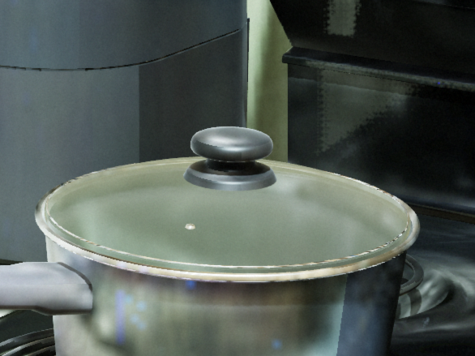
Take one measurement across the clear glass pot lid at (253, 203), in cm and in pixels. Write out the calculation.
Real span ≈ 19.0 cm
Endpoints: (37, 203), (405, 203)
Span in the image = 405 - 37 = 368 px
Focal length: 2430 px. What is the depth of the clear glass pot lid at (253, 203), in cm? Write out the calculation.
Distance from the camera = focal length × real span / span in the image = 2430 × 19.0 / 368 = 125.5 cm
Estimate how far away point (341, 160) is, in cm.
167.1
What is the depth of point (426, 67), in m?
1.618
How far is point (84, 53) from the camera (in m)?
1.571
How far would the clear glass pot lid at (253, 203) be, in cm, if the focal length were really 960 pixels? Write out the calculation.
Distance from the camera = focal length × real span / span in the image = 960 × 19.0 / 368 = 49.6 cm
